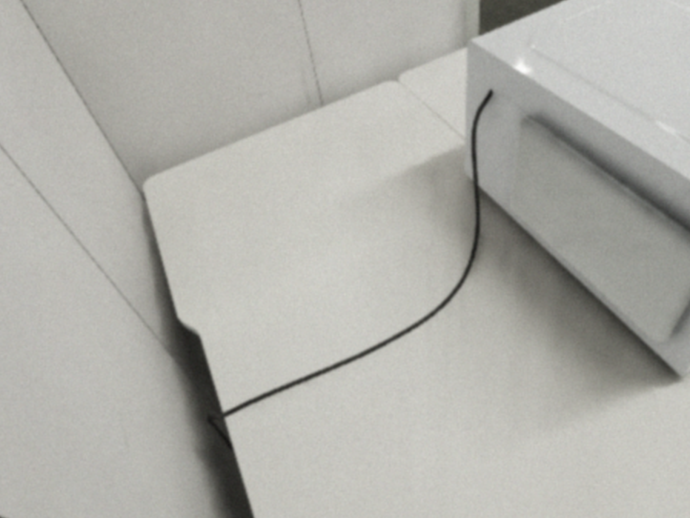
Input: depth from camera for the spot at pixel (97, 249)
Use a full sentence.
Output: The spot at pixel (97, 249) appears at a camera distance of 69.9 cm.
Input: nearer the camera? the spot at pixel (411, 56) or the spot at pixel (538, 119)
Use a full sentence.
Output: Comparing how far the spot at pixel (411, 56) and the spot at pixel (538, 119) are from the camera, the nearer is the spot at pixel (538, 119).
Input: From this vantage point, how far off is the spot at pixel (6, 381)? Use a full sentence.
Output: The estimated depth of the spot at pixel (6, 381) from the camera is 34.2 cm.
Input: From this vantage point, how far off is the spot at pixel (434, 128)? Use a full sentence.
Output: The spot at pixel (434, 128) is at a depth of 100.4 cm.
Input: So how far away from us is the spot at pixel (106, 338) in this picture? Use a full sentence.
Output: By my estimate, the spot at pixel (106, 338) is 57.8 cm from the camera.
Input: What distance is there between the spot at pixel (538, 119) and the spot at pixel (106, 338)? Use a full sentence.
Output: Taking depth into account, the spot at pixel (538, 119) and the spot at pixel (106, 338) are 58.0 cm apart.
